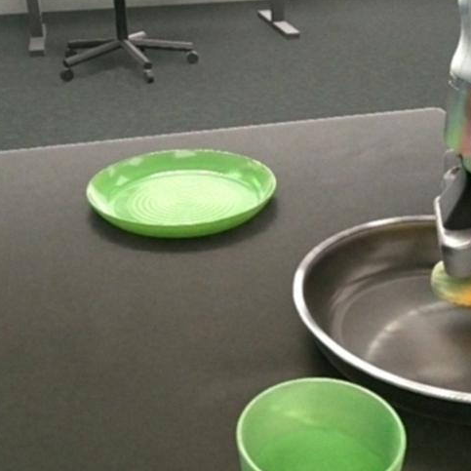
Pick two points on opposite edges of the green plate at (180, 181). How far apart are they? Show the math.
Actual size ≈ 18.4 cm
Opposite edges: (87, 193), (272, 193)
Apparent size = 272 − 87 = 185 px
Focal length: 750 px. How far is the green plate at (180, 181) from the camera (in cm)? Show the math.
Distance = focal length × actual size ÷ apparent size = 750 × 18.4 ÷ 185 = 74.6 cm
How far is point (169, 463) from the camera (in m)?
0.434
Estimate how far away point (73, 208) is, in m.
0.751
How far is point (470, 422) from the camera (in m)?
0.444
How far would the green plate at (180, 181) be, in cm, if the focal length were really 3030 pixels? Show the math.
Distance = focal length × actual size ÷ apparent size = 3030 × 18.4 ÷ 185 = 301.4 cm
